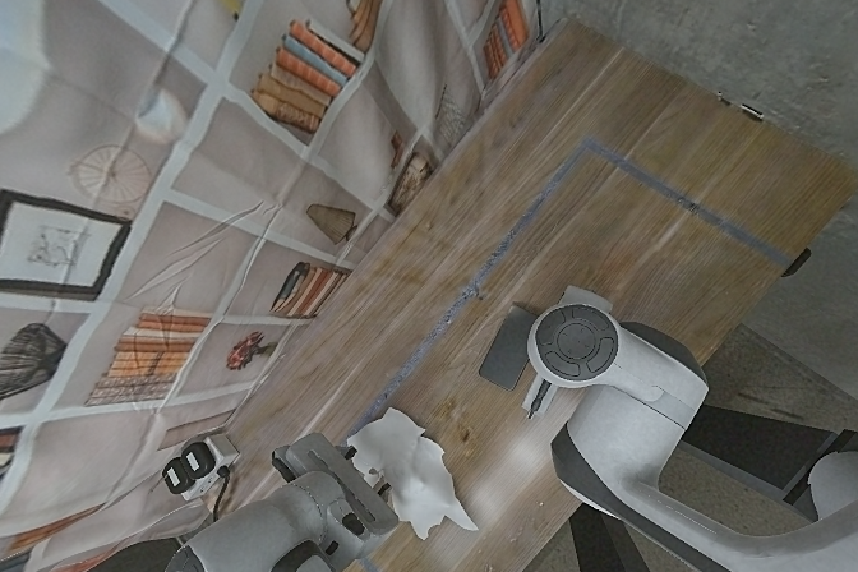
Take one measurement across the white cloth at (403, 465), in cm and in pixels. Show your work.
Physical span ≈ 27.0 cm
Edges: (367, 424), (452, 520)
Apparent span = √((452 − 367)² + (520 − 424)²) = 128 px
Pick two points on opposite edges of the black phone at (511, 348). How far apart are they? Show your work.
Physical span ≈ 16.8 cm
Edges: (494, 384), (530, 311)
Apparent span = √((530 − 494)² + (384 − 311)²) = 81 px
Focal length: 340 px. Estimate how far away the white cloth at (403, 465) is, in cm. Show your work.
Distance = focal length × physical span / apparent span = 340 × 27.0 / 128 = 71.7 cm
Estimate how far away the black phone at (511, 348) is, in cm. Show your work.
Distance = focal length × physical span / apparent span = 340 × 16.8 / 81 = 70.5 cm
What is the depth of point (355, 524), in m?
0.436
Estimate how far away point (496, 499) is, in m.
0.704
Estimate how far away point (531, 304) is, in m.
0.737
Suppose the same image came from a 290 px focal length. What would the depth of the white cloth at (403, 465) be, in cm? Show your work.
Distance = focal length × physical span / apparent span = 290 × 27.0 / 128 = 61.2 cm
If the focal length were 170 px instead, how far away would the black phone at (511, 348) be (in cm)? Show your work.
Distance = focal length × physical span / apparent span = 170 × 16.8 / 81 = 35.3 cm
